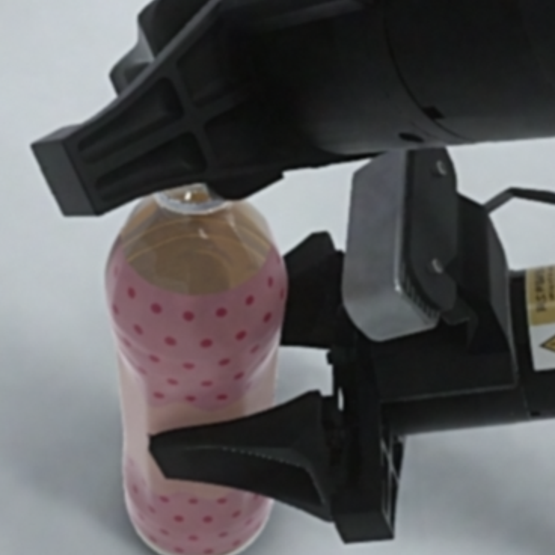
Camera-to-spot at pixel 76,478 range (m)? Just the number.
0.576
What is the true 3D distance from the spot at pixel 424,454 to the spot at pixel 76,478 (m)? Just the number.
0.164
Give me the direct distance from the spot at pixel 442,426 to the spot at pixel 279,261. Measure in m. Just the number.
0.087
